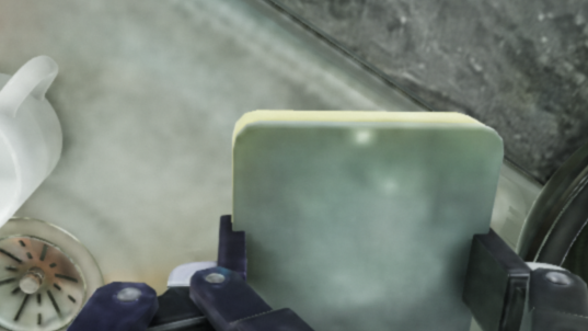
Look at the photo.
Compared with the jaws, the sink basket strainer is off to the left.
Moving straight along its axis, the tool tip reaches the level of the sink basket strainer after 21.1 cm.
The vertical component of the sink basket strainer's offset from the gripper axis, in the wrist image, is 13.7 cm down.
